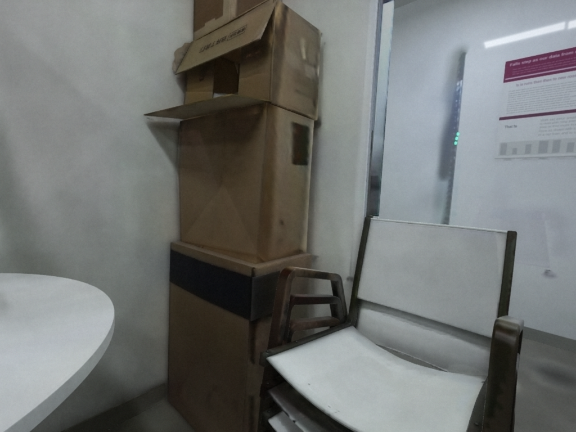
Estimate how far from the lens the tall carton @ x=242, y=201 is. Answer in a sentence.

The estimated depth of the tall carton @ x=242, y=201 from the camera is 105.5 cm.

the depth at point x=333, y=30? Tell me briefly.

The range from the camera to point x=333, y=30 is 117.2 cm.

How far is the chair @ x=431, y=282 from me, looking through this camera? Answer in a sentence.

The photo places the chair @ x=431, y=282 at a depth of 92.5 cm.

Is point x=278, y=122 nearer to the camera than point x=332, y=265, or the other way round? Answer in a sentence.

When point x=332, y=265 and point x=278, y=122 are compared by distance to the camera, the closer is point x=278, y=122.

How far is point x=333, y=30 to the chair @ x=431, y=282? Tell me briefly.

distance from point x=333, y=30 to the chair @ x=431, y=282 is roughly 102.9 cm

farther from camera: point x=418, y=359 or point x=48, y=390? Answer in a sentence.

Given point x=418, y=359 and point x=48, y=390, the farther one from the lens is point x=418, y=359.

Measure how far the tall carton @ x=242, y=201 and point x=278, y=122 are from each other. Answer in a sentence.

A straight line from the tall carton @ x=242, y=201 to point x=278, y=122 would be 30.4 cm long.

